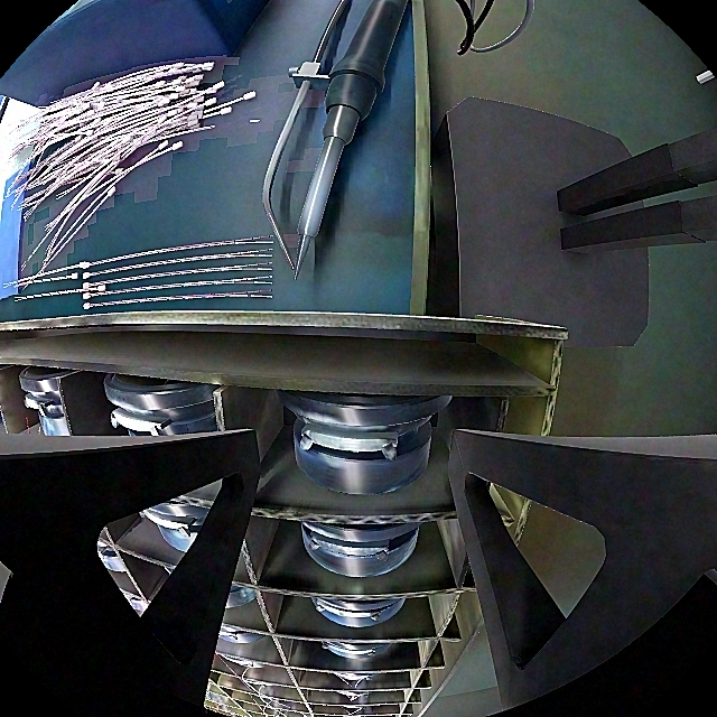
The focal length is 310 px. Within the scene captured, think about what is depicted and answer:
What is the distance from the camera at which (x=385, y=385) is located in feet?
0.240

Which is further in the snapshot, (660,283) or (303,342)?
(660,283)

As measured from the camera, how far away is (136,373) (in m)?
0.075

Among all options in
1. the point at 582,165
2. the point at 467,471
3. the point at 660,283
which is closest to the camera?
the point at 467,471

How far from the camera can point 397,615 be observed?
0.372 ft

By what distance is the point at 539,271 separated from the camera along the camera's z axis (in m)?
0.601

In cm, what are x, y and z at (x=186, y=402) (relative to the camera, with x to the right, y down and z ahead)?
(-5.2, 1.3, 8.4)

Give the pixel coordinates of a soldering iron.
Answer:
(346, 77)

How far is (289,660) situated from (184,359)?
16.8cm

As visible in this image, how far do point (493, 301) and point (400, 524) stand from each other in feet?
2.042

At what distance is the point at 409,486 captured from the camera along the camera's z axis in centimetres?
9.5

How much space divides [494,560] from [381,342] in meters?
0.088

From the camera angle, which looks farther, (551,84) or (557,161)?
(551,84)

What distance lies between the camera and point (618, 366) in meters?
0.891

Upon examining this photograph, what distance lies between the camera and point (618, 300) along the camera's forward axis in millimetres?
604

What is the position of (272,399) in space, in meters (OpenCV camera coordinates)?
(-0.035, 0.017, 0.123)

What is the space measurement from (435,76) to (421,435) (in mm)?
1145

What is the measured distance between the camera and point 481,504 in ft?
0.215
